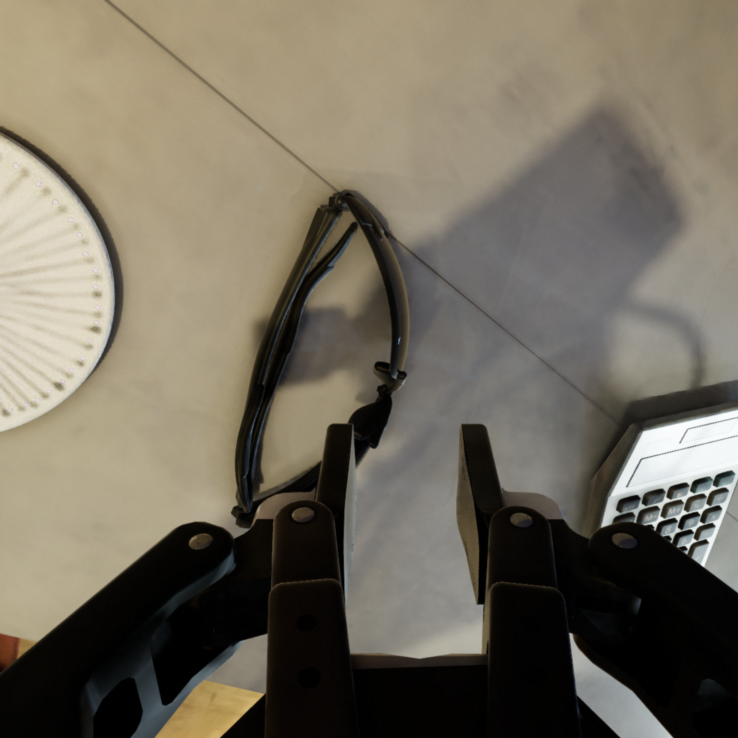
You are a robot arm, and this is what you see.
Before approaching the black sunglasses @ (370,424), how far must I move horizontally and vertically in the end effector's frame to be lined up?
Go 1.3 centimetres to the left and 3.2 centimetres down.
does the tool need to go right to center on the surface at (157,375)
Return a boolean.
False
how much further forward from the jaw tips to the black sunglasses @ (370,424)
Close to 7.3 centimetres.
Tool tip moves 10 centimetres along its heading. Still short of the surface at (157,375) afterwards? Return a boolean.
False
